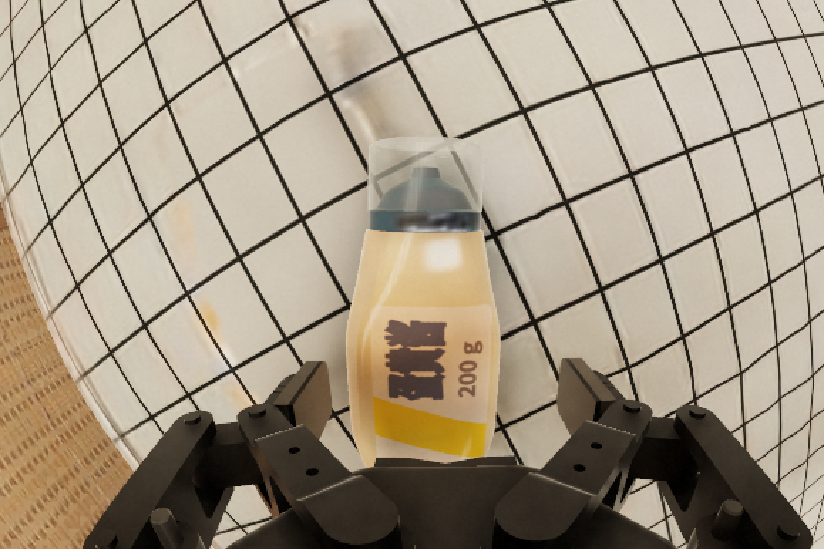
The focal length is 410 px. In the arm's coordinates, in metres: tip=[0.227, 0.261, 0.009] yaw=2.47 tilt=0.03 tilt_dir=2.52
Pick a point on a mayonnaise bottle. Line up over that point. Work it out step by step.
Mayonnaise bottle: at (441, 393)
Where the gripper would land: (443, 369)
Gap right in the image ≈ -0.001 m
Gap up in the image ≈ -0.011 m
Image right, in the arm's axes = (cos(yaw), sin(yaw)) = (cos(2.47), sin(2.47)) = (-0.783, 0.622)
Image up, in the arm's axes = (-sin(yaw), cos(yaw)) = (-0.622, -0.783)
Move = gap right × image right + gap up × image up = -0.001 × (-0.783, 0.622) + (-0.011) × (-0.622, -0.783) = (0.008, 0.008) m
Target = tip + move = (0.227, 0.261) + (0.008, 0.008) = (0.235, 0.269) m
Distance to move = √(0.008² + 0.008²) = 0.011 m
Lined up to begin with (within 0.02 m)? 0.011 < 0.02, so yes
